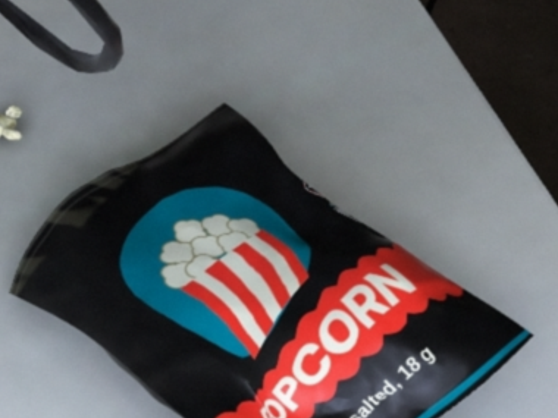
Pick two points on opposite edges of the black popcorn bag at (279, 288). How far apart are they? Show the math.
Real span ≈ 10.0 cm
Edges: (176, 413), (344, 211)
Span in pixels = √((344 - 176)² + (413 - 211)²) = 263 px
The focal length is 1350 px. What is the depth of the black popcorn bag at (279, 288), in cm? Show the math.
Depth = focal length × real span / span in pixels = 1350 × 10.0 / 263 = 51.3 cm
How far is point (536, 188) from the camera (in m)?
0.601
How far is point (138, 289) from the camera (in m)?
0.516
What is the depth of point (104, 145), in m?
0.638
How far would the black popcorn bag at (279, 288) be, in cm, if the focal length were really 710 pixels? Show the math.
Depth = focal length × real span / span in pixels = 710 × 10.0 / 263 = 27.0 cm
